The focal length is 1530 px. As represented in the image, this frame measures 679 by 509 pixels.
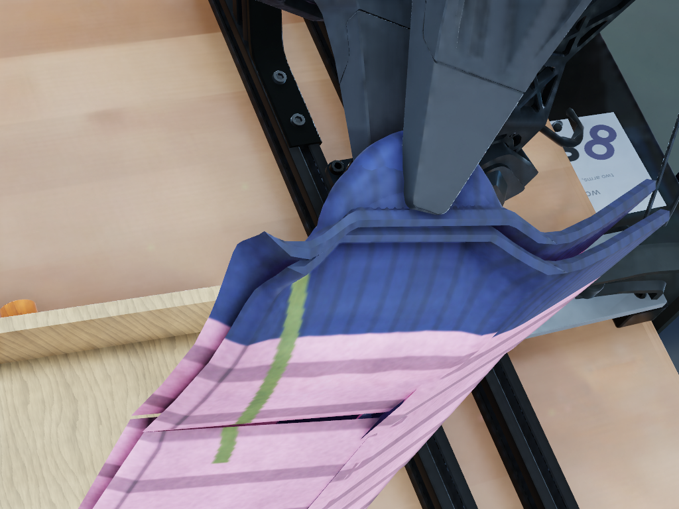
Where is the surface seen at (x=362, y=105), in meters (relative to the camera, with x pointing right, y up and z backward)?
(0.006, 0.037, -0.380)

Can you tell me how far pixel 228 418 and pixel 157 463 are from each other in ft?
0.086

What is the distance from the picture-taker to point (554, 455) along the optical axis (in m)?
0.807

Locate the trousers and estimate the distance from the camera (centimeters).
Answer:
(331, 401), 41.7 centimeters

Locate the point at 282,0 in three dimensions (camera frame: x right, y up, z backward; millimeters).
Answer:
(-17, 76, -460)

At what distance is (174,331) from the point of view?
0.780m

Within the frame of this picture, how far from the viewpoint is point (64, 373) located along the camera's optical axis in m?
0.755

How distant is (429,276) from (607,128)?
3.665 feet

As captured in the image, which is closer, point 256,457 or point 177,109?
point 256,457

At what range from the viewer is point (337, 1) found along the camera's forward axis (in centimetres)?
38.8

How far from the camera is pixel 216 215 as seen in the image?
2.747 feet

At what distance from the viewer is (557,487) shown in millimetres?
798

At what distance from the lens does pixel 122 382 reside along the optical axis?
763mm

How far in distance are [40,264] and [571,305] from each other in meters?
0.292

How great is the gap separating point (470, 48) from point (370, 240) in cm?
5.1

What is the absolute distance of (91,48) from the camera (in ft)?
2.843

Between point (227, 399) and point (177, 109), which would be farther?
point (177, 109)

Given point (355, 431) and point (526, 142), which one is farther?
point (526, 142)
